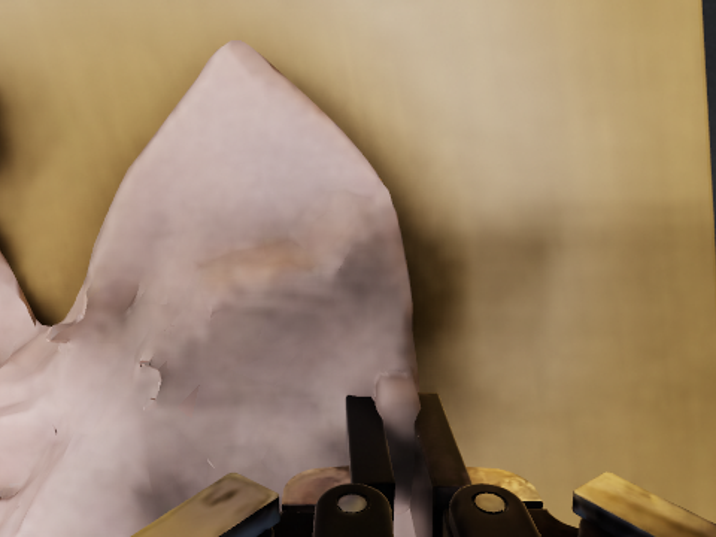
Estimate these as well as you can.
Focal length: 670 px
How far does the point at 663,378 lie from the point of view of this shot, in cm? Number only.
=> 16.5
How far does the point at 624,515 lie from the point of view of this shot, in cm? Number only.
=> 9.6
How far does the point at 118,379 lie from the point of view of this shot, in cm? Number only.
=> 12.8
